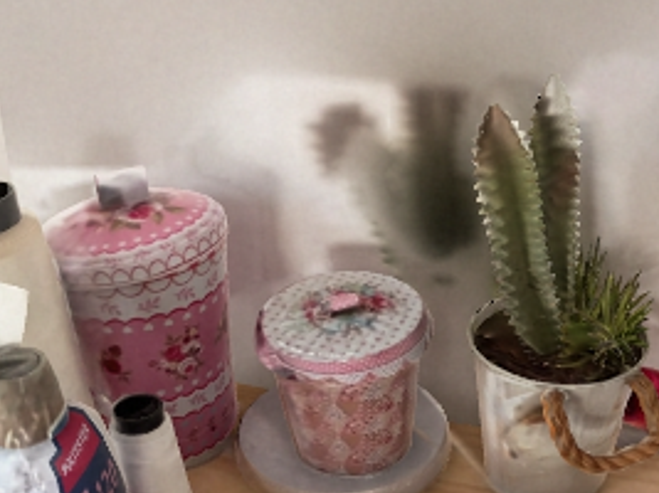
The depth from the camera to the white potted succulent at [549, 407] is 44.7 cm.
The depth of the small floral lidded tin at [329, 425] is 51.4 cm.
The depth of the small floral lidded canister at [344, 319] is 51.9 cm.
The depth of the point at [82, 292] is 52.3 cm.
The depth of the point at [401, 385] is 51.4 cm.
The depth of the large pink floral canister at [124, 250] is 51.7 cm.
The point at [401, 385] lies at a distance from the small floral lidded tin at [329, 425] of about 5.2 cm.
